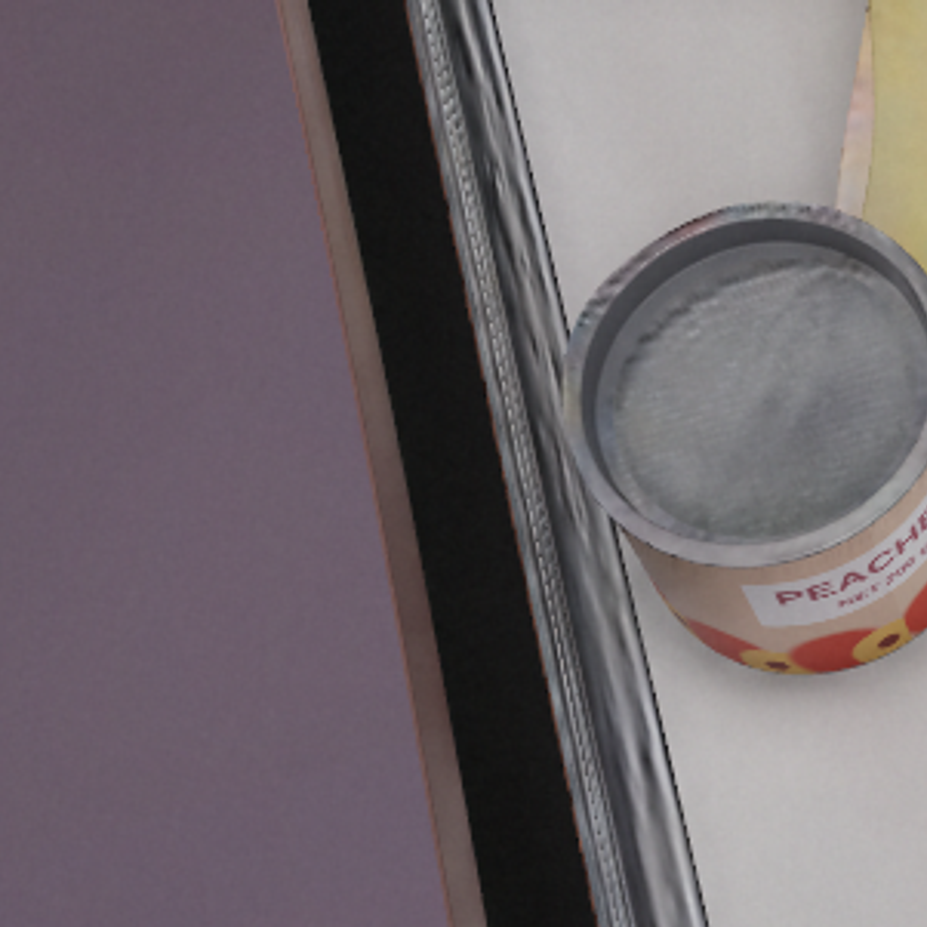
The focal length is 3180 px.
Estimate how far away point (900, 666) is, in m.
0.559
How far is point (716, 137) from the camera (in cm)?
60.7
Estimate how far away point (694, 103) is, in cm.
61.1
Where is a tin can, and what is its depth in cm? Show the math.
Location: (777, 488)
Edge pixels: (661, 237), (924, 630)
Size in the image = √((924 − 661)² + (630 − 237)²) = 473 px
Actual size ≈ 8.2 cm
Depth = focal length × actual size ÷ size in the image = 3180 × 8.2 ÷ 473 = 55.1 cm
